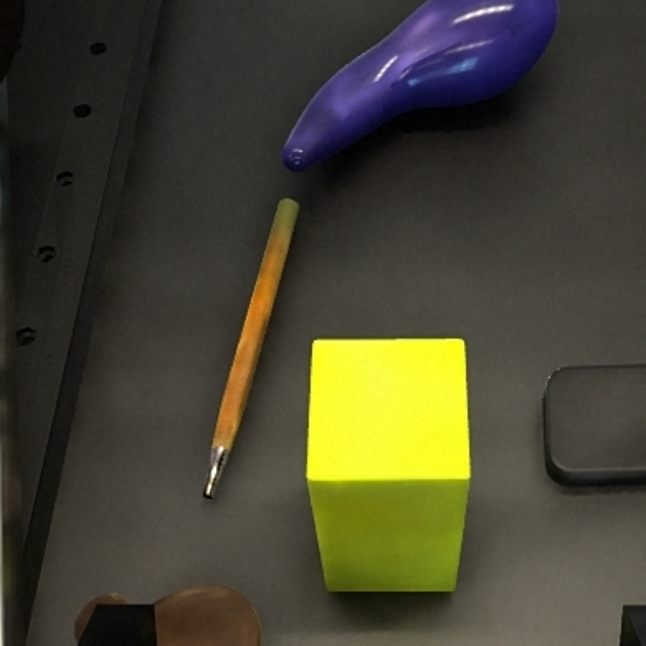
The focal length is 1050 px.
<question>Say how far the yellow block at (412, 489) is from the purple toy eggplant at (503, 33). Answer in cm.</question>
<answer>Roughly 15.4 cm.</answer>
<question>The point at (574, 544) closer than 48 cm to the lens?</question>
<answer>Yes.</answer>
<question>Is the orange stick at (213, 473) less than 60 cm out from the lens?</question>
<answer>Yes.</answer>
